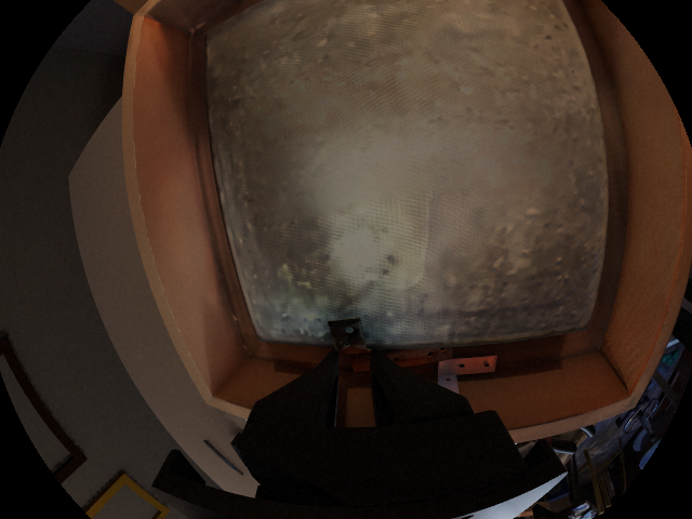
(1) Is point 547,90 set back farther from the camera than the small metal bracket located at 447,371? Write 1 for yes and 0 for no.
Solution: 0
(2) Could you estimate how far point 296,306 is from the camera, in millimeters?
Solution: 127 millimeters
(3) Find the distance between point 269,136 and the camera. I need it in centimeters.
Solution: 10.2 centimeters
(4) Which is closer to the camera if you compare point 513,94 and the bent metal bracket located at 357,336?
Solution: point 513,94
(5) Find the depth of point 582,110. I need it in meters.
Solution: 0.060 meters
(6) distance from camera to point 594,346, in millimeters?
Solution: 107 millimeters
